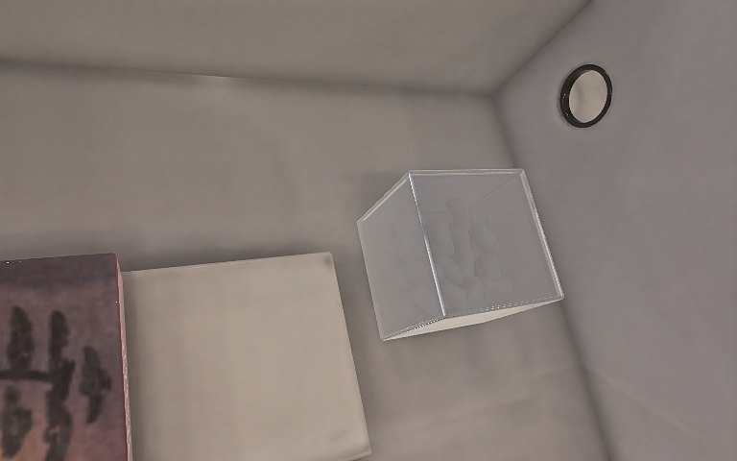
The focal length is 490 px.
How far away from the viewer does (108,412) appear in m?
0.088

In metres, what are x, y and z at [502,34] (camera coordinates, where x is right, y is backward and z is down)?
(0.050, -0.183, -0.074)

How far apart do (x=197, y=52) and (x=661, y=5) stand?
14.8 centimetres

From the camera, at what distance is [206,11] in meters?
0.143

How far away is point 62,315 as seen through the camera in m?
0.090

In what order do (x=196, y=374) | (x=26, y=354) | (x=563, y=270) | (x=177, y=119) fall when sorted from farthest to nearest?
1. (x=563, y=270)
2. (x=177, y=119)
3. (x=196, y=374)
4. (x=26, y=354)

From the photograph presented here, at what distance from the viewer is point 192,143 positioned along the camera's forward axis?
16.1 cm

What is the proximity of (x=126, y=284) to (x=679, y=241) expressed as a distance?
16.0 cm

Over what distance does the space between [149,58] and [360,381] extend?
0.125m

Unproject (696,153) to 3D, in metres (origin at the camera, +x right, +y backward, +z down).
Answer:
(0.098, -0.146, -0.023)

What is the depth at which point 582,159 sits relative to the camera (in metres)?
0.184

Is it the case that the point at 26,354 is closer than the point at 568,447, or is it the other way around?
the point at 26,354

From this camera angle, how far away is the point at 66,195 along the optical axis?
14.1 centimetres

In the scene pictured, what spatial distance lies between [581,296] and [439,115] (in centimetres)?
9.3

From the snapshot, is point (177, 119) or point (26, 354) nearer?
point (26, 354)

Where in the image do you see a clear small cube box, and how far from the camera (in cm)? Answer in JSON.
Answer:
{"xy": [492, 256], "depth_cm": 14.0}

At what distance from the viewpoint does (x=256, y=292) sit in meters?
0.127

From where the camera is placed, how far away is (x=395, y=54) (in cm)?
18.2
